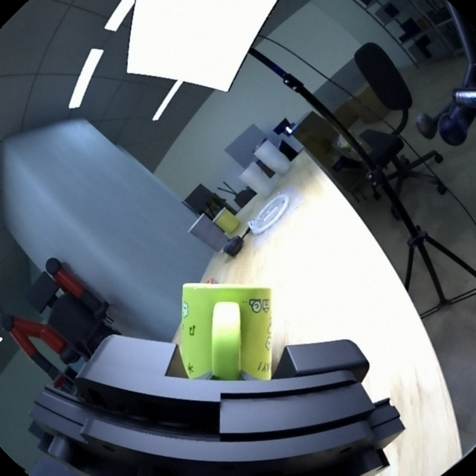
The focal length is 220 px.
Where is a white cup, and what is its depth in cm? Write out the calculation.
Position in the image: (251, 178)
Opposite edges: (245, 168), (269, 193)
Span in pixels = sqrt((269 - 245)**2 + (193 - 168)**2) = 35 px
Real span ~ 12.7 cm
Distance = focal length * real span / span in pixels = 220 * 12.7 / 35 = 79.8 cm
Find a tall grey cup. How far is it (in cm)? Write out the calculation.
Position in the image: (204, 233)
Opposite edges: (204, 243), (217, 226)
Span in pixels = sqrt((217 - 204)**2 + (243 - 226)**2) = 21 px
Real span ~ 7.2 cm
Distance = focal length * real span / span in pixels = 220 * 7.2 / 21 = 75.4 cm
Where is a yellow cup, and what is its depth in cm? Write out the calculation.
Position in the image: (228, 222)
Opposite edges: (218, 214), (235, 229)
Span in pixels = sqrt((235 - 218)**2 + (229 - 214)**2) = 23 px
Real span ~ 8.9 cm
Distance = focal length * real span / span in pixels = 220 * 8.9 / 23 = 85.1 cm
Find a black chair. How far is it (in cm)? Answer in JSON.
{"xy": [382, 80], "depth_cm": 82.2}
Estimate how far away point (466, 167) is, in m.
0.702
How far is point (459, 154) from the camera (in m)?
0.786
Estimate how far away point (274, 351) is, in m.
0.213
